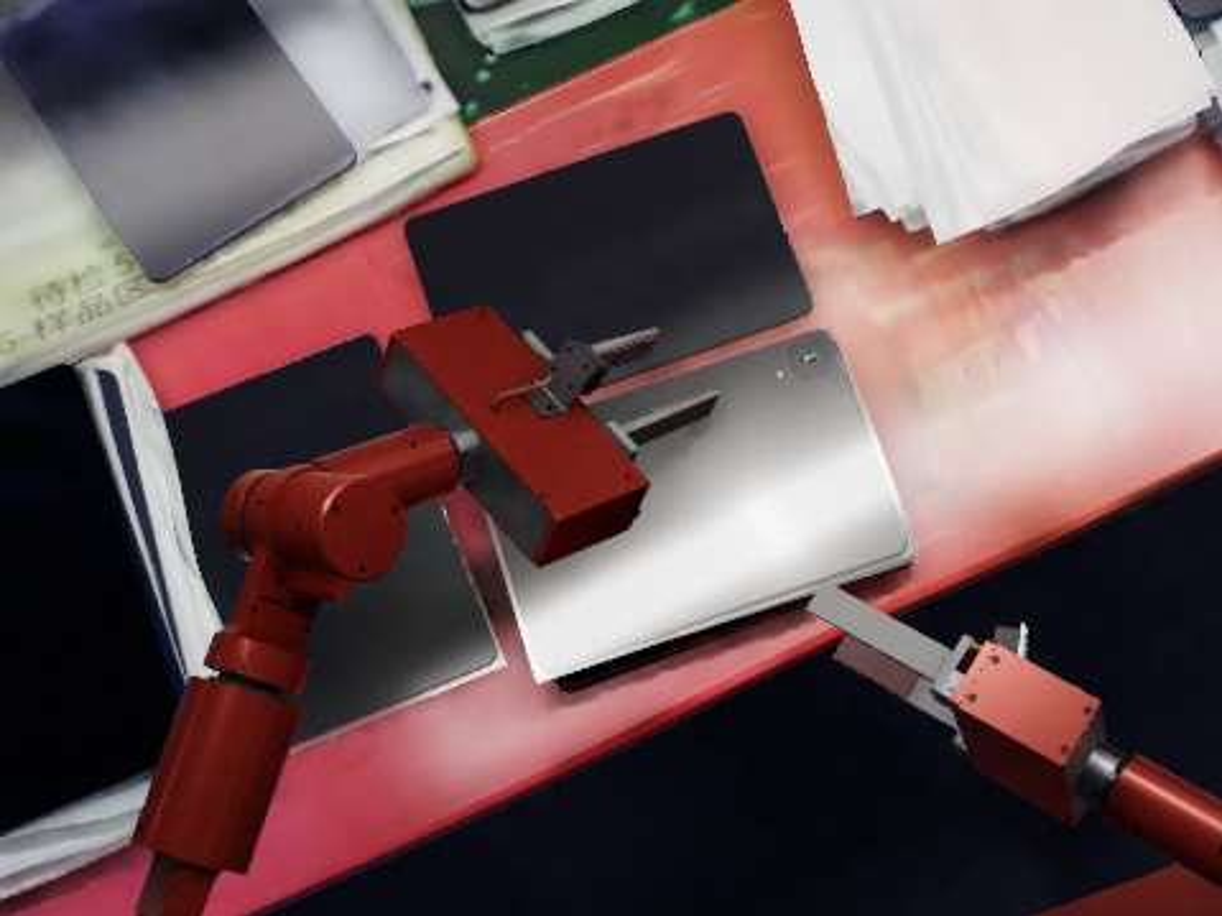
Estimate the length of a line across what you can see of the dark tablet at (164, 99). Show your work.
Physical size: about 16.3 cm
Endpoints: (69, 162), (270, 31)
Apparent size = sqrt((270 - 69)^2 + (162 - 31)^2) = 240 px
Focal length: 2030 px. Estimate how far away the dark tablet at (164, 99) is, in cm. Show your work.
Distance = focal length * physical size / apparent size = 2030 * 16.3 / 240 = 137.9 cm
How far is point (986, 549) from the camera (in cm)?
133.3
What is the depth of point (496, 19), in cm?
146.5
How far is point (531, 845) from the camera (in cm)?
202.4
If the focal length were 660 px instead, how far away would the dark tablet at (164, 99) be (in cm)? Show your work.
Distance = focal length * physical size / apparent size = 660 * 16.3 / 240 = 44.8 cm
